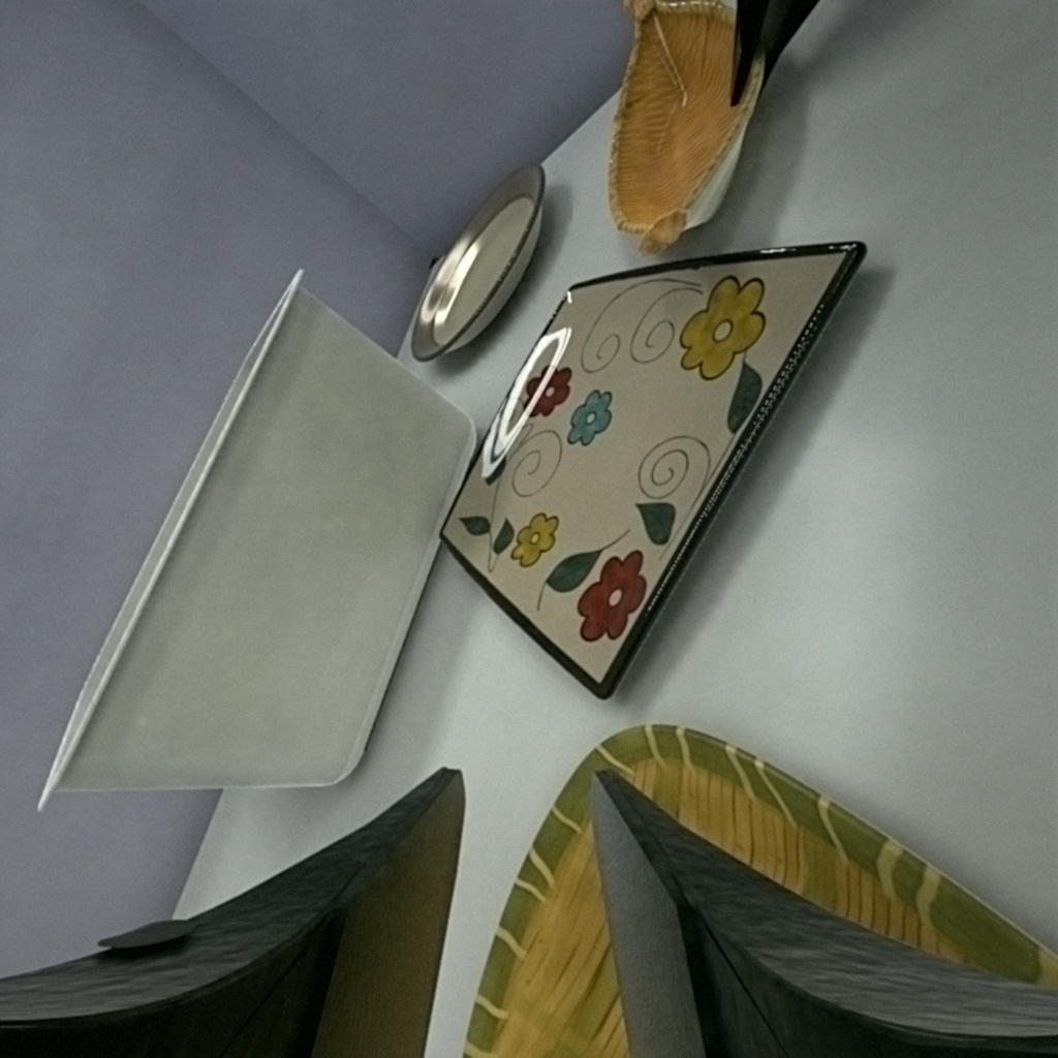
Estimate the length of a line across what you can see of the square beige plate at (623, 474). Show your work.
Physical size ≈ 21.5 cm
Opposite edges: (514, 623), (727, 253)
Apparent size = √((727 - 514)² + (623 - 253)²) = 427 px
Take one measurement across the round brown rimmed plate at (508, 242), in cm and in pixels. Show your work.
Physical size ≈ 20.4 cm
Opposite edges: (428, 361), (543, 169)
Apparent size = √((543 - 428)² + (361 - 169)²) = 224 px
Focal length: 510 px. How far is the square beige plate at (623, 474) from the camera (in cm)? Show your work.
Distance from the camera = focal length · physical size / apparent size = 510 · 21.5 / 427 = 25.7 cm
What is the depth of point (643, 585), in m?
0.217
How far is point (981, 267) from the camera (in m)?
0.178
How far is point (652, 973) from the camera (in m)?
0.064
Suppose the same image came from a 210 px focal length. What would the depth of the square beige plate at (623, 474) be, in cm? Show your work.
Distance from the camera = focal length · physical size / apparent size = 210 · 21.5 / 427 = 10.6 cm
